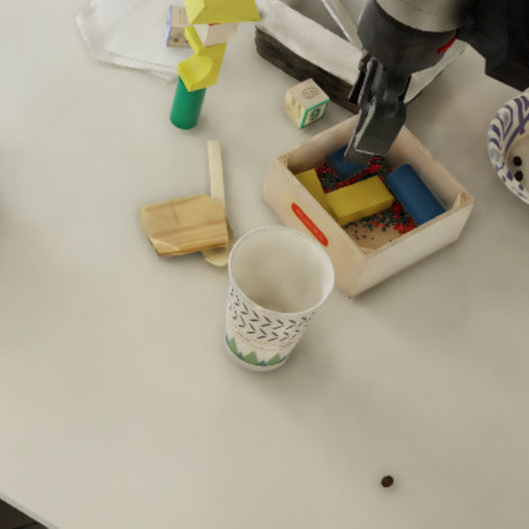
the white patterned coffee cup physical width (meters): 0.08
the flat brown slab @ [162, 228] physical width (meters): 0.07
